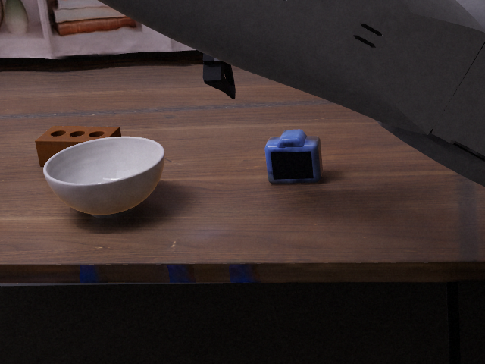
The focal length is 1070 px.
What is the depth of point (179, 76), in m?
1.729
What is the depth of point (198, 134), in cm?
147.9
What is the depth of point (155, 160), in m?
1.290
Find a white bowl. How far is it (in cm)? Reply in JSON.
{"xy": [98, 168], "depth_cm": 132.1}
